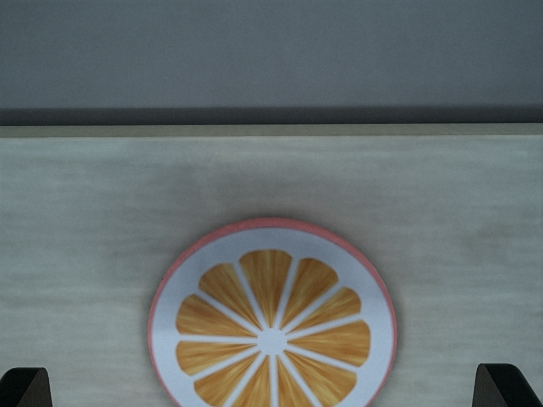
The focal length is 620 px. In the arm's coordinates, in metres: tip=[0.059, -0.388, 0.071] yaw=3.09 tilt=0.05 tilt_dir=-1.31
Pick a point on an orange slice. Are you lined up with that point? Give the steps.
Orange slice: at (208, 327)
Where the gripper would land: (266, 319)
Gap right in the picture ≈ -0.014 m
Gap up in the picture ≈ -0.003 m
Picture right, in the arm's axes = (cos(yaw), sin(yaw)) = (cos(3.09), sin(3.09)) = (-0.999, 0.052)
Picture up, in the arm's axes = (-sin(yaw), cos(yaw)) = (-0.052, -0.999)
Move = gap right × picture right + gap up × picture up = -0.014 × (-0.999, 0.052) + (-0.003) × (-0.052, -0.999) = (0.014, 0.002) m
Goal = tip + move = (0.059, -0.388) + (0.014, 0.002) = (0.073, -0.386) m
Length of the move = √(0.014² + 0.002²) = 0.014 m
Lined up (within 0.02 m)? 0.014 < 0.02, so yes
